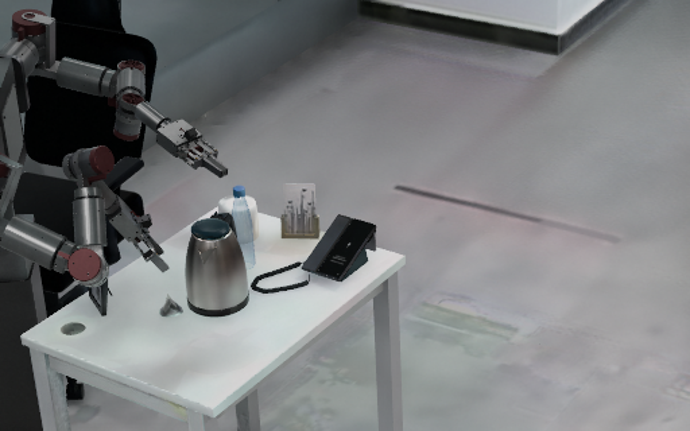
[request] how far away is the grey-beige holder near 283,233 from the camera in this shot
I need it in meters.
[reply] ~4.34 metres
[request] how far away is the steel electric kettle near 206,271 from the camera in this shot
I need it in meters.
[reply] ~3.94 metres
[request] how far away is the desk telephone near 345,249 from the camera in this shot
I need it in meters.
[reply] ~4.15 metres
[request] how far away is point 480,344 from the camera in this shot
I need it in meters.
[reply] ~5.25 metres
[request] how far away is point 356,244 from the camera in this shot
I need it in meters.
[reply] ~4.15 metres
